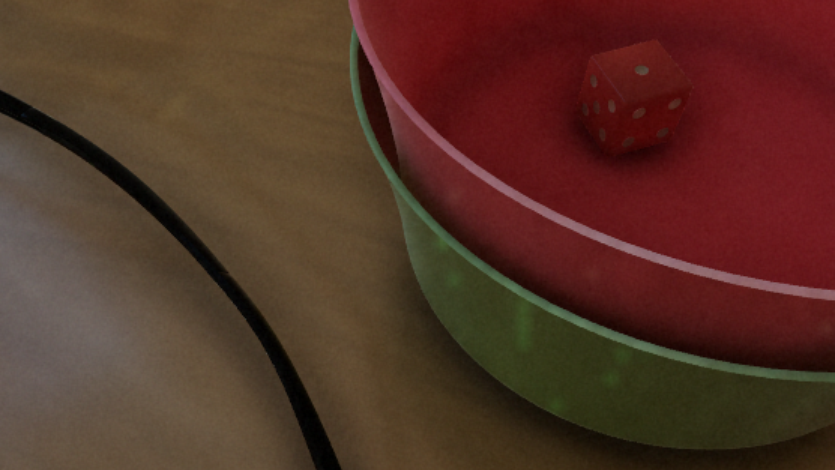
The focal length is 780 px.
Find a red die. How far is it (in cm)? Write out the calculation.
Pixel: (622, 92)
Edge pixels: (576, 112), (690, 81)
Apparent span = √((690 - 576)² + (112 - 81)²) = 118 px
True span ≈ 2.2 cm
Depth = focal length · true span / apparent span = 780 · 2.2 / 118 = 14.5 cm
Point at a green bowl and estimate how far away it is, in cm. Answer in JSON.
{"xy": [521, 352], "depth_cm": 12.1}
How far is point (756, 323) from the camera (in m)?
0.091
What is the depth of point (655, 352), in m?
0.094
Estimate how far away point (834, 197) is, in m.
0.147
